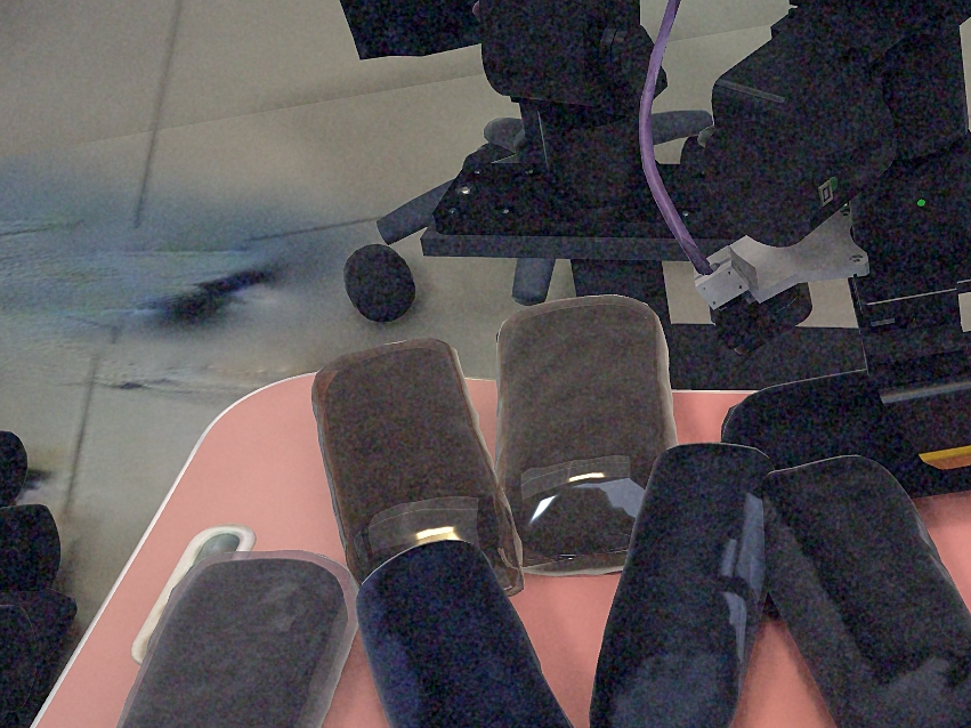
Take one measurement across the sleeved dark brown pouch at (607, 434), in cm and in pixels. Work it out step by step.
Physical size ≈ 8.6 cm
Opposite edges: (496, 438), (676, 432)
Apparent size = sqrt((676 - 496)^2 + (438 - 432)^2) = 180 px
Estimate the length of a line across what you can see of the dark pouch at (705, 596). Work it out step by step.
Physical size ≈ 6.4 cm
Opposite edges: (620, 575), (762, 611)
Apparent size = sqrt((762 - 620)^2 + (611 - 575)^2) = 146 px
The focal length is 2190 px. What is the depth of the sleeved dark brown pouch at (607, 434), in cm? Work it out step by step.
Distance from the camera = focal length * physical size / apparent size = 2190 * 8.6 / 180 = 104.6 cm
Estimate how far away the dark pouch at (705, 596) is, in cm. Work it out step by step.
Distance from the camera = focal length * physical size / apparent size = 2190 * 6.4 / 146 = 96.0 cm
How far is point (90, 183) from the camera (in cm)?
205.2
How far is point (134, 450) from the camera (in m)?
1.652
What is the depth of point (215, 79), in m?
2.213
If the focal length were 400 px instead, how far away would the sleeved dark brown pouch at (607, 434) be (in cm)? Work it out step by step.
Distance from the camera = focal length * physical size / apparent size = 400 * 8.6 / 180 = 19.1 cm
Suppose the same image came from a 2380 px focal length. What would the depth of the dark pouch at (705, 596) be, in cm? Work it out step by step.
Distance from the camera = focal length * physical size / apparent size = 2380 * 6.4 / 146 = 104.3 cm
